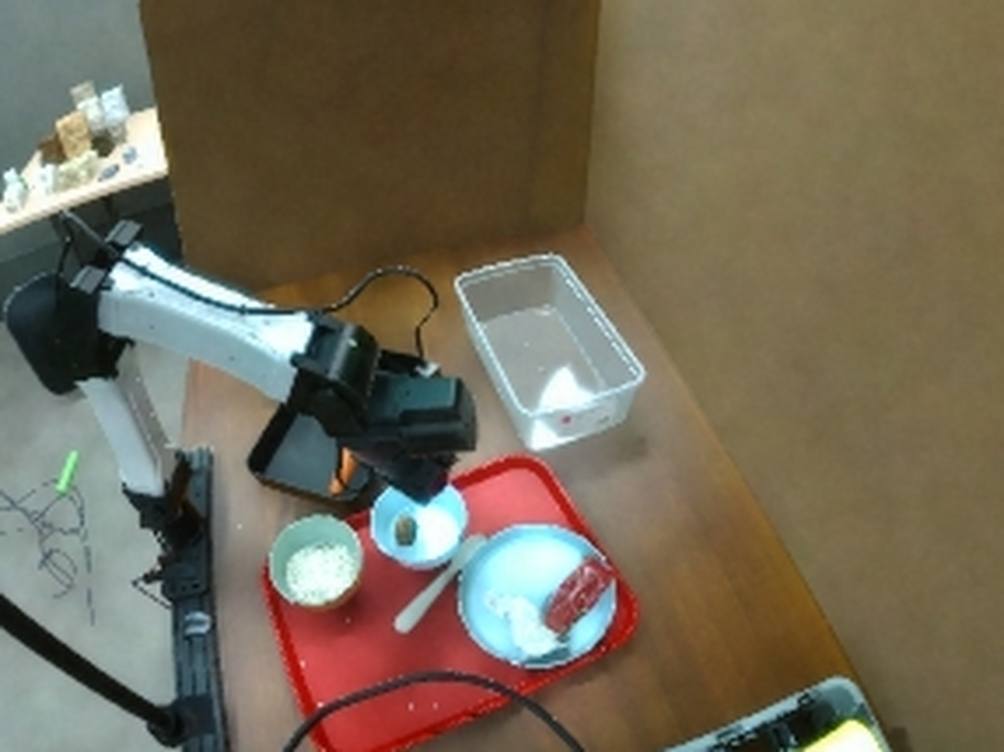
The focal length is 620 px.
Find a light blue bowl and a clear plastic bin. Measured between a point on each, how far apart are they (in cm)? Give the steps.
Light blue bowl: at (435, 526), depth ≈ 76.4 cm
Clear plastic bin: at (512, 313), depth ≈ 105.4 cm
Gap in the image plane ≈ 31.3 cm
Depth gap = 105.4 − 76.4 = 29.0 cm
Distance = √(gap in the image plane² + depth gap²) = √(31.3² + 29.0²) = 42.7 cm
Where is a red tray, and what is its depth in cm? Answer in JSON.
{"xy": [320, 638], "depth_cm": 64.7}
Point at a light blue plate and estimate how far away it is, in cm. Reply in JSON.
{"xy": [522, 554], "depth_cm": 74.9}
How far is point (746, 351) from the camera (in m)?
0.790
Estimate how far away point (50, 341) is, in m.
0.382
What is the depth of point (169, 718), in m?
0.512
